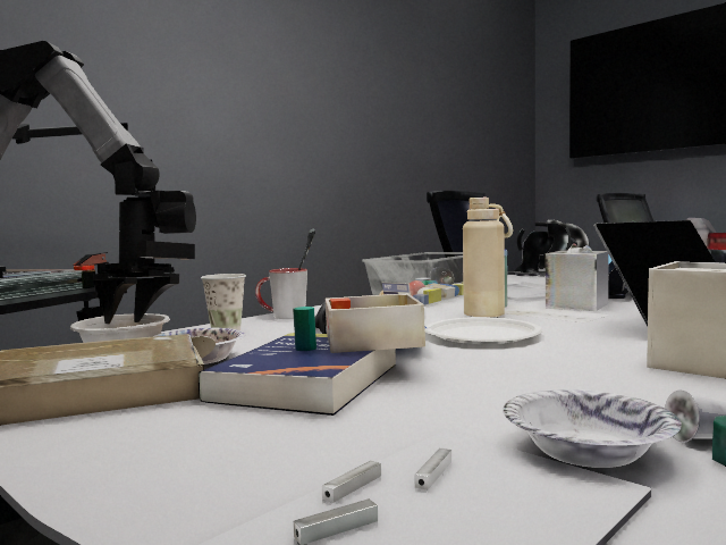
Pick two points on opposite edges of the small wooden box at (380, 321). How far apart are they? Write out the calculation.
Real size ~ 13.3 cm
Edges: (326, 325), (424, 319)
Apparent size = sqrt((424 - 326)**2 + (325 - 319)**2) = 98 px
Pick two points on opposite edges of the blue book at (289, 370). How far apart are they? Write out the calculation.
Real size ~ 21.3 cm
Edges: (217, 363), (377, 379)
Apparent size = sqrt((377 - 217)**2 + (379 - 363)**2) = 161 px
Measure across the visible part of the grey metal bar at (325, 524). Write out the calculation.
Real size ~ 6.2 cm
Edges: (293, 534), (377, 509)
Apparent size = sqrt((377 - 293)**2 + (534 - 509)**2) = 88 px
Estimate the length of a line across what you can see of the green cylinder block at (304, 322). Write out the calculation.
Real size ~ 6.2 cm
Edges: (303, 306), (306, 350)
Apparent size = sqrt((306 - 303)**2 + (350 - 306)**2) = 44 px
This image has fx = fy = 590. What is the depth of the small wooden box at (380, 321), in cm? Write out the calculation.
Depth = focal length * real size / apparent size = 590 * 13.3 / 98 = 80.1 cm
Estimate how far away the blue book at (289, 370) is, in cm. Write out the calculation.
Depth = focal length * real size / apparent size = 590 * 21.3 / 161 = 78.1 cm
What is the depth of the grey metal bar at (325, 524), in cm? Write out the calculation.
Depth = focal length * real size / apparent size = 590 * 6.2 / 88 = 41.6 cm
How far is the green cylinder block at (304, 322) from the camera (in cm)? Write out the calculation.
Depth = focal length * real size / apparent size = 590 * 6.2 / 44 = 83.1 cm
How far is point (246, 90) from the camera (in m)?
2.54
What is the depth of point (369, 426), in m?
0.65
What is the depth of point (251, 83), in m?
2.56
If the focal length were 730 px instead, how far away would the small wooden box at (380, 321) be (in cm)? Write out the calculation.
Depth = focal length * real size / apparent size = 730 * 13.3 / 98 = 99.1 cm
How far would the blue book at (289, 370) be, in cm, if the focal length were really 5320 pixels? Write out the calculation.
Depth = focal length * real size / apparent size = 5320 * 21.3 / 161 = 703.8 cm
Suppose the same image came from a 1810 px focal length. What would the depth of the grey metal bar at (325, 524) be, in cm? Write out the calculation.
Depth = focal length * real size / apparent size = 1810 * 6.2 / 88 = 127.5 cm
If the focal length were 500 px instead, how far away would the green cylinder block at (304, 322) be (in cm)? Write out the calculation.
Depth = focal length * real size / apparent size = 500 * 6.2 / 44 = 70.5 cm
